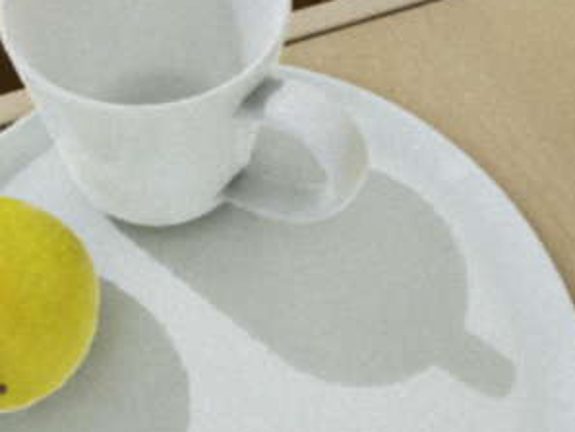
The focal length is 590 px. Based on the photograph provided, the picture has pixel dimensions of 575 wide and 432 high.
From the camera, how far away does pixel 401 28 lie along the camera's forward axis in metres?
0.327

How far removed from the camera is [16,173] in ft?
0.818

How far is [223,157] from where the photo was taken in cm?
20.2

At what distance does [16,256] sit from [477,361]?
17.3 cm

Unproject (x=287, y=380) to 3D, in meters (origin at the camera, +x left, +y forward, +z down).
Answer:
(0.002, 0.230, 0.061)

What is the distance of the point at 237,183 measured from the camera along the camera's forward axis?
0.231 m

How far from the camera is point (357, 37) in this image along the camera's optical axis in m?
0.320

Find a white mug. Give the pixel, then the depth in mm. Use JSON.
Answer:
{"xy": [130, 10], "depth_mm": 230}

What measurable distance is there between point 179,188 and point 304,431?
0.098m

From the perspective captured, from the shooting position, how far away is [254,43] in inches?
8.63

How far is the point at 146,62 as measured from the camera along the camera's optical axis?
0.258m

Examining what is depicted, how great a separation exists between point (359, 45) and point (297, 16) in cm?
3.6

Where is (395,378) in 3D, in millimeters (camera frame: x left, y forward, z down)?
(-38, 237, 60)

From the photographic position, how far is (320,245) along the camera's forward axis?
0.841 ft

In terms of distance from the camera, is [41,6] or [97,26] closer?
[41,6]

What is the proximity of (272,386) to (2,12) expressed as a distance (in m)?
0.161

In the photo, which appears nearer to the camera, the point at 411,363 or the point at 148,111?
the point at 148,111

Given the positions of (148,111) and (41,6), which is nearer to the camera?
(148,111)
